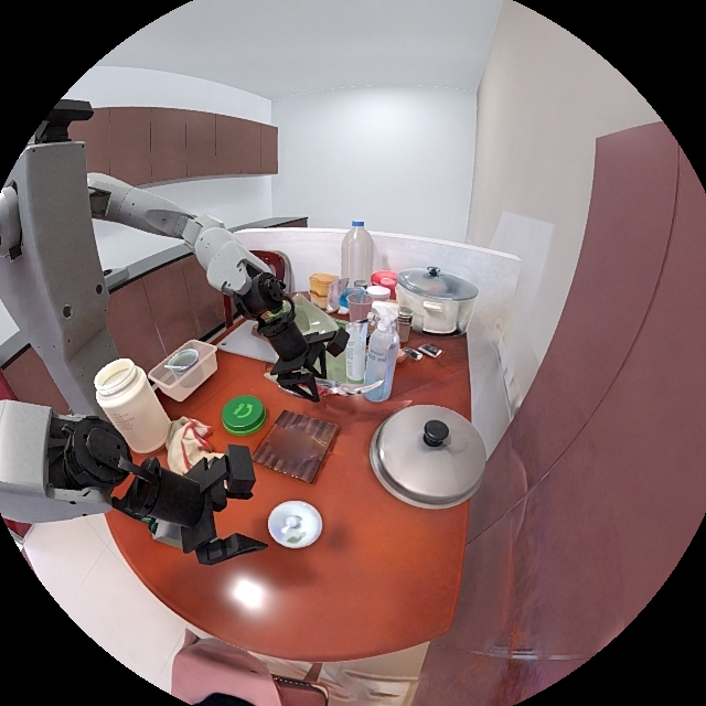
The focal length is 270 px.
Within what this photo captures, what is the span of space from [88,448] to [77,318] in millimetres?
495

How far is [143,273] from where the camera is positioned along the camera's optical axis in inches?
55.25

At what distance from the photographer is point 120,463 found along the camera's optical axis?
151mm

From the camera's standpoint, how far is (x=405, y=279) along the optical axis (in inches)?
34.27

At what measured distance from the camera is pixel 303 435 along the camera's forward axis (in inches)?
21.03

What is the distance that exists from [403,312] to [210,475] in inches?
27.48

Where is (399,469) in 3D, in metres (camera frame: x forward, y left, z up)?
(0.445, -0.084, -0.210)

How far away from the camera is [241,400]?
0.581m

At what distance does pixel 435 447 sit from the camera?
1.531ft

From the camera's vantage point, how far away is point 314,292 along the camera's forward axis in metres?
1.057

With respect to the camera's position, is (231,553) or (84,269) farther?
(84,269)

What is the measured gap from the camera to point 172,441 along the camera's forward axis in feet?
1.519

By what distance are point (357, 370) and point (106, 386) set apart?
0.545 meters

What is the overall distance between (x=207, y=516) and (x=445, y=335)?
2.791 ft

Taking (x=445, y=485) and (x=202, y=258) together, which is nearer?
(x=445, y=485)

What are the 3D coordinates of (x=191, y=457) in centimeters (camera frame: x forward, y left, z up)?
(44.6, 32.9, -21.2)

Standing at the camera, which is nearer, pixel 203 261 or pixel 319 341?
pixel 319 341

